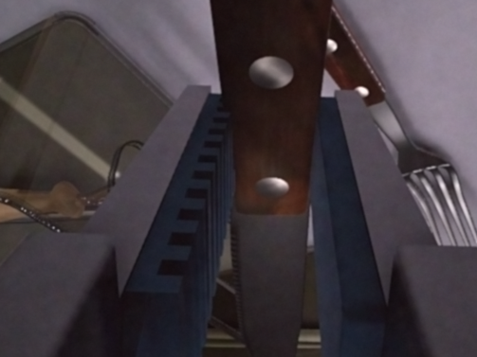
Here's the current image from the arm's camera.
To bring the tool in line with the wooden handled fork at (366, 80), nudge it right.
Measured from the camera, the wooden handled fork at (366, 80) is 20 centimetres away.
